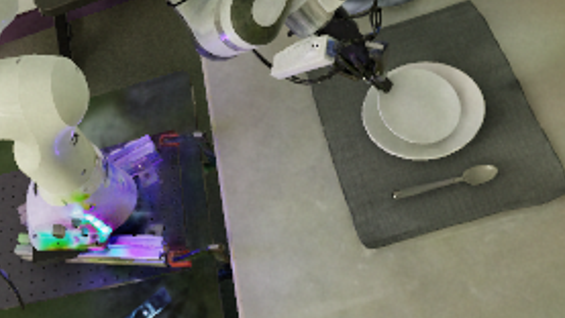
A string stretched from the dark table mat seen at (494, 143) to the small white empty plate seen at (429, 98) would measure 5.1 in.
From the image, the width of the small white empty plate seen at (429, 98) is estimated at 5.5 in.
